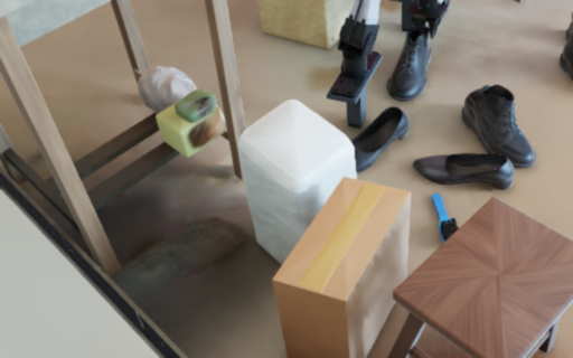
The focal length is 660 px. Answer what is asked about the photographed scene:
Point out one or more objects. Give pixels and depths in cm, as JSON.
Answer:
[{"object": "black pump shoe", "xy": [494, 171], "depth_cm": 161.2}, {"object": "black ankle boot", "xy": [416, 59], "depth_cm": 196.0}, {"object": "brown cardboard box", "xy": [332, 293], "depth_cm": 113.8}, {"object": "small stool", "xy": [501, 286], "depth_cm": 108.6}, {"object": "blue shoe brush", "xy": [445, 229], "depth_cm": 155.2}]

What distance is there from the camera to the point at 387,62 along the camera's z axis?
6.841 feet

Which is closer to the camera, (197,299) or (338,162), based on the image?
(338,162)

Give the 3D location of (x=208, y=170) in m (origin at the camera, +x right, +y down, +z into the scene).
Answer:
(-0.214, -0.023, 1.821)

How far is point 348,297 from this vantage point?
113.1cm

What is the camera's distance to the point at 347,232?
1.232 m

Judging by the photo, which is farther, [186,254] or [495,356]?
[186,254]

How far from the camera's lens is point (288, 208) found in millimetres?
1393

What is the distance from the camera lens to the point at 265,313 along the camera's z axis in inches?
58.23

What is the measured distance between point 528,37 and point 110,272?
1460mm

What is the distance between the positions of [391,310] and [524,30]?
1.152 m

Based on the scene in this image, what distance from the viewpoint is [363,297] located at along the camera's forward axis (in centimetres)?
121.2

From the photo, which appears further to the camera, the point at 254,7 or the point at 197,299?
the point at 254,7

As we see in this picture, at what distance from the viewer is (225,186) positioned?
5.815ft

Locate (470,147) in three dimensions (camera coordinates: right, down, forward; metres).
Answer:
(0.495, -0.086, 1.783)

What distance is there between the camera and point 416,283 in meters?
1.107

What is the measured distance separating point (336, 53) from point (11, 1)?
1237mm

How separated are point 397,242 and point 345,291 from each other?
22.6 centimetres
